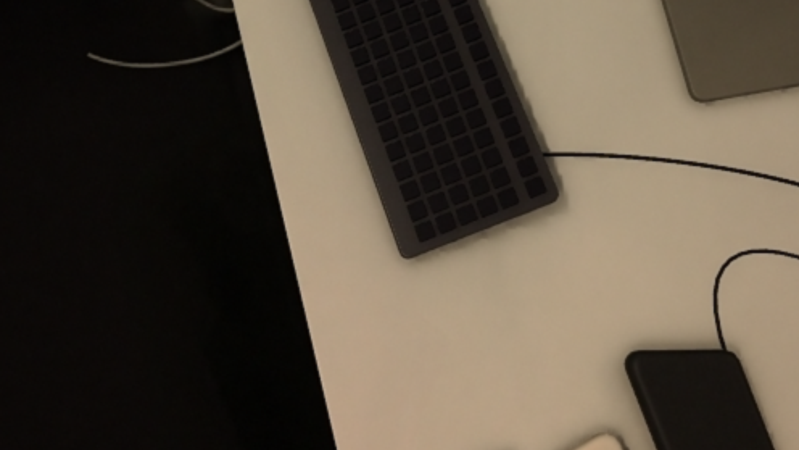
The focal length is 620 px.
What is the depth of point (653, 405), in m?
0.494
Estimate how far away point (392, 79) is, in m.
0.553
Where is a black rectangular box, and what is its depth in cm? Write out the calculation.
Location: (685, 423)
Endpoints: (654, 442), (755, 402)
Size in pixels = √((755 - 654)² + (442 - 402)²) = 109 px
Actual size ≈ 8.7 cm
Depth = focal length × actual size / size in pixels = 620 × 8.7 / 109 = 49.5 cm
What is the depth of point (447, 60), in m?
0.552
